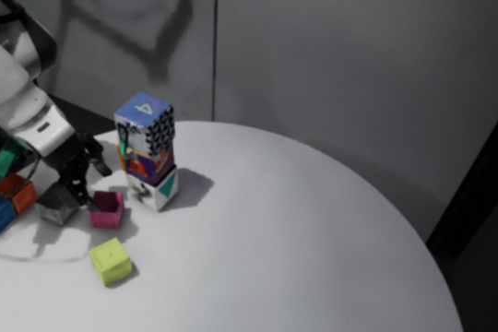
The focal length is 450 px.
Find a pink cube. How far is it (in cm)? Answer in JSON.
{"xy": [116, 204], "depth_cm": 88.4}
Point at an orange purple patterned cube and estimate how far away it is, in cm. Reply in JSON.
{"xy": [140, 165], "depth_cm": 85.9}
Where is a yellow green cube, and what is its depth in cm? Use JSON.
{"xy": [119, 266], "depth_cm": 80.3}
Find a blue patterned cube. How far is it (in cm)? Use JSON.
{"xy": [153, 124], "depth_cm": 78.7}
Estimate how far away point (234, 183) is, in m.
1.016
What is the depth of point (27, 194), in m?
0.909
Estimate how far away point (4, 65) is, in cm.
65.2
